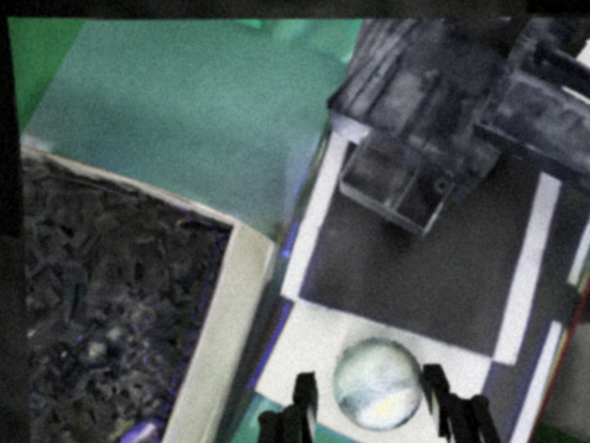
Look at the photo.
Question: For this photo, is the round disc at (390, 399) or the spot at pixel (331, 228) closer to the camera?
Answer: the round disc at (390, 399)

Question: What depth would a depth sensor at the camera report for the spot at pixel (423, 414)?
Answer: about 184 mm

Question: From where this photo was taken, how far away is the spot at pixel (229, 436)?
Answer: about 208 mm

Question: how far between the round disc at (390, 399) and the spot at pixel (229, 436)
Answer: about 106 mm

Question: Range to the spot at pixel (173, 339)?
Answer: about 179 mm

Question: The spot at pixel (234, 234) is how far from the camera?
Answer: about 170 mm

